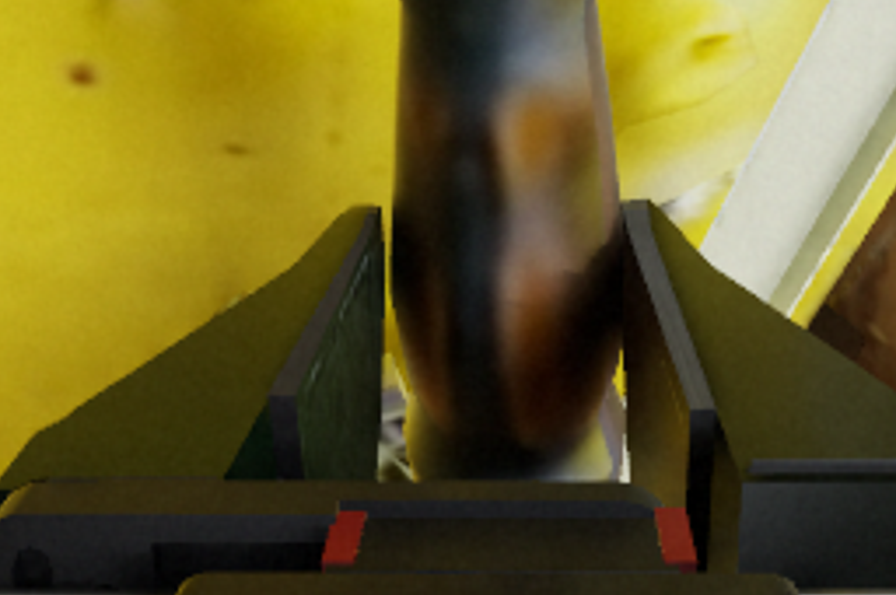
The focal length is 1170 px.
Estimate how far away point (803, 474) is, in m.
0.11
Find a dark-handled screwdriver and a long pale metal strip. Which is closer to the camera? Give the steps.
Dark-handled screwdriver: pixel (519, 257), depth ≈ 16.1 cm
Long pale metal strip: pixel (782, 197), depth ≈ 28.7 cm
Comparison: 16.1 < 28.7
Closer to the camera: dark-handled screwdriver
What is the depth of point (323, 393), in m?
0.14
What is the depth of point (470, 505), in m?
0.10
